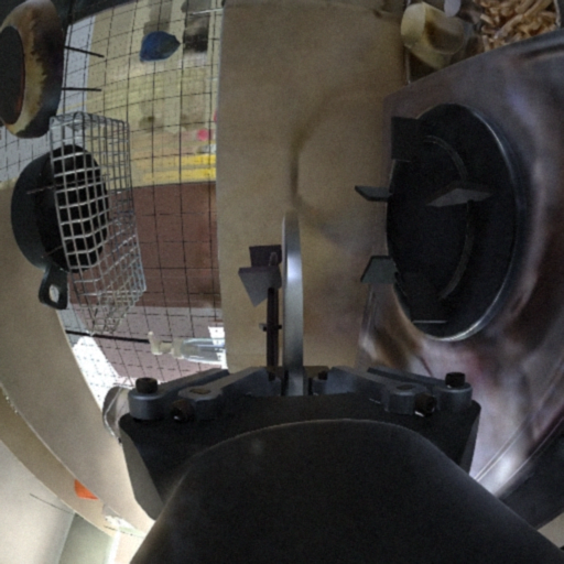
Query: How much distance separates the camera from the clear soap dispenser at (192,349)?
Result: Roughly 53.3 cm.
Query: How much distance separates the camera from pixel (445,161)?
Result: Roughly 19.0 cm.
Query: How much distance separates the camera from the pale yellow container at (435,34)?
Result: Roughly 22.1 cm.
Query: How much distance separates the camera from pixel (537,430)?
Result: Roughly 9.4 cm.
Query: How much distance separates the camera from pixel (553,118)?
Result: Roughly 7.9 cm.
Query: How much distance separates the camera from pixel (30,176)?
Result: Roughly 25.7 cm.
